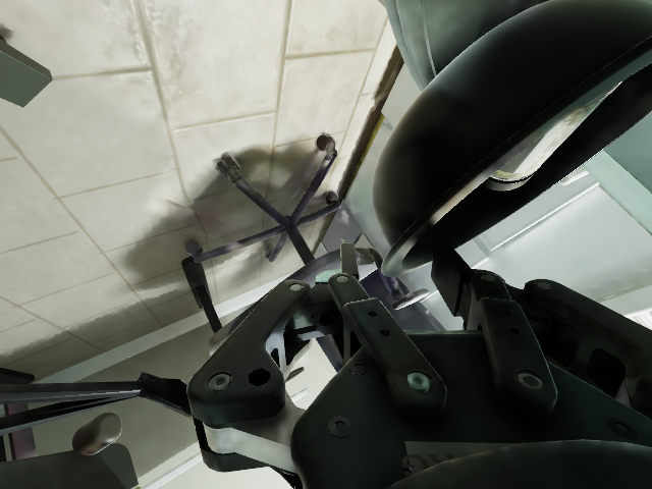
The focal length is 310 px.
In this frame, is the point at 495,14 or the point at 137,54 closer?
the point at 495,14

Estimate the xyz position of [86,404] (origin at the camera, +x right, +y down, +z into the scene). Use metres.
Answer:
(-0.083, 0.055, 0.107)

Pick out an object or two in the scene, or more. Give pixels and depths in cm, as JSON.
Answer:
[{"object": "black office chair", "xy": [313, 264], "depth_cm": 82.4}]

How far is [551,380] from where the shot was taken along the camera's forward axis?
2.76 inches

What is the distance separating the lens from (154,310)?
1.613 metres

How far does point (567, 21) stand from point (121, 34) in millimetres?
733

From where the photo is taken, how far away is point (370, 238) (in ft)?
4.621

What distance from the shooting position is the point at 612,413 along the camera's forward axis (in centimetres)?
7.0

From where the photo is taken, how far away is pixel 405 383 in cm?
7.1

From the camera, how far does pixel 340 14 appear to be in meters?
0.769

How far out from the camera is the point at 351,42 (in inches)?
33.63

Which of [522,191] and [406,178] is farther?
[522,191]

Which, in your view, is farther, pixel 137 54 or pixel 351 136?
pixel 351 136

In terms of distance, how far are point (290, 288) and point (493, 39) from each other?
122 millimetres

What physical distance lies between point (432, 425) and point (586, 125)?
0.224 meters

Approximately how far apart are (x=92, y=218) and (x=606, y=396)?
1.123 metres

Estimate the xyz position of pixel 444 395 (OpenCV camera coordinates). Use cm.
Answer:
(2.6, 3.3, 6.8)

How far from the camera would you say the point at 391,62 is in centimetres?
99.7
